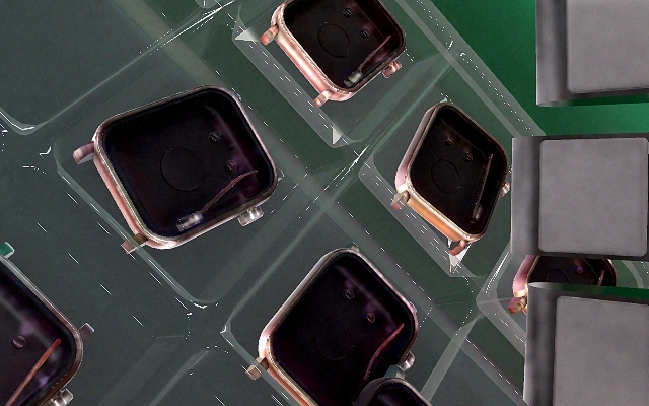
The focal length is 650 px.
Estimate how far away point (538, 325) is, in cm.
15.6
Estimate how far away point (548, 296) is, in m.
0.155
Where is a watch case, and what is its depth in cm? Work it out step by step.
Position in the image: (189, 185)
Edge pixels: (144, 105), (213, 228)
Apparent span = sqrt((213 - 144)^2 + (228 - 105)^2) = 141 px
Physical span ≈ 3.7 cm
Distance = focal length * physical span / apparent span = 650 * 3.7 / 141 = 17.1 cm
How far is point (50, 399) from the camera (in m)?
0.140
